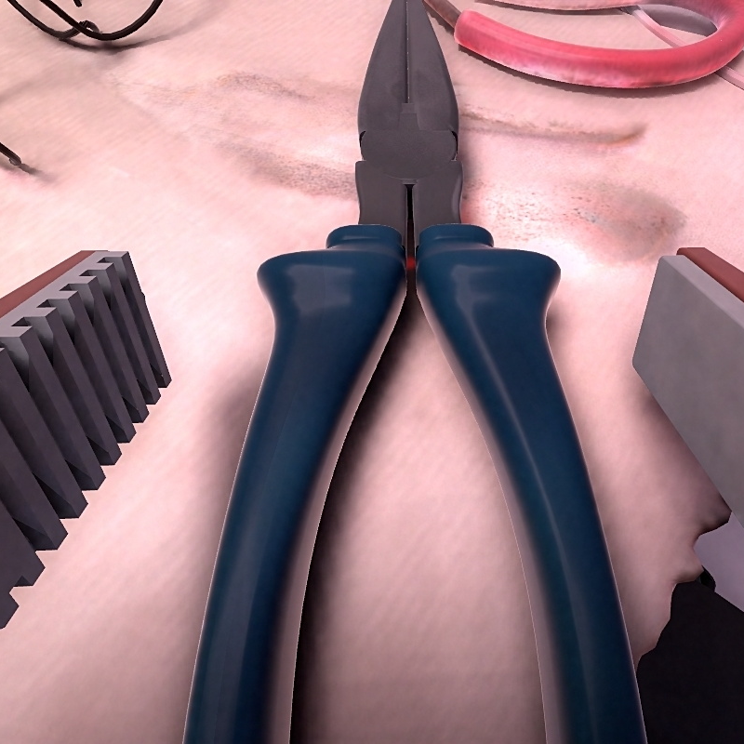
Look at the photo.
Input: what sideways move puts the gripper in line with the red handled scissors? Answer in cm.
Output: right: 9.1
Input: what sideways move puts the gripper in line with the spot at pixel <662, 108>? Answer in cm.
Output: right: 6.8
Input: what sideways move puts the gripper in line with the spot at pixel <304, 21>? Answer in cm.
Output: left: 2.7
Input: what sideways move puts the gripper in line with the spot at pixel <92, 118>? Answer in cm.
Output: left: 7.6
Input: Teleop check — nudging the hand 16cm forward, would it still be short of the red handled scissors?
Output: no
